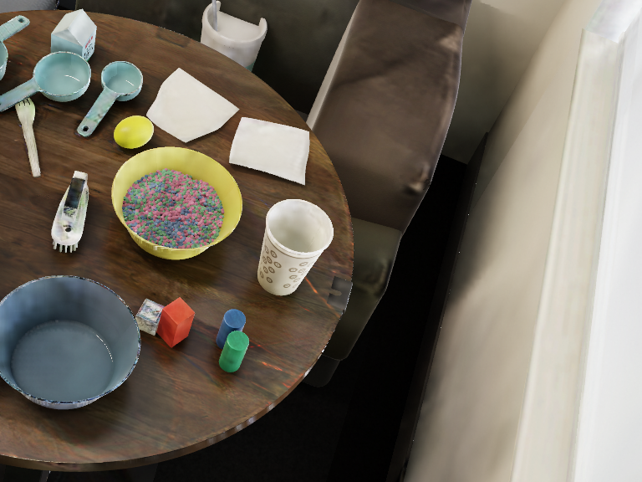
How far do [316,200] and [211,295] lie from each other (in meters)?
0.246

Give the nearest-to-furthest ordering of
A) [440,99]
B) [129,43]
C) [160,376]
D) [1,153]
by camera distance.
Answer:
[160,376], [1,153], [129,43], [440,99]

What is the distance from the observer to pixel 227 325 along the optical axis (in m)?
1.205

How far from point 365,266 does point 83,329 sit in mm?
881

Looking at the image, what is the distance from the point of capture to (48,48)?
1.478 metres

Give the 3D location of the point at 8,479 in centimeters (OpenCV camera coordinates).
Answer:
(-46.4, 35.5, 142.7)

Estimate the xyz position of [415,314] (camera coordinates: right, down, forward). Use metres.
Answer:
(0.268, 0.206, 2.706)

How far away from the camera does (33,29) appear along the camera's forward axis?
1493mm

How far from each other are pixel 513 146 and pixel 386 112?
1.883 ft

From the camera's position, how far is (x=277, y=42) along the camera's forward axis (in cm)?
243.8

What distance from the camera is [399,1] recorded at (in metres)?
2.300

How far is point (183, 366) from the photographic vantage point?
1.220 m

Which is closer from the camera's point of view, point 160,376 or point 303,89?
point 160,376

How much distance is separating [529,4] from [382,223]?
3.045 ft

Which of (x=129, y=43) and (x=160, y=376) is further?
(x=129, y=43)

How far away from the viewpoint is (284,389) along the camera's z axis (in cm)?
123.9

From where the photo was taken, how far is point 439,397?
86.08 inches
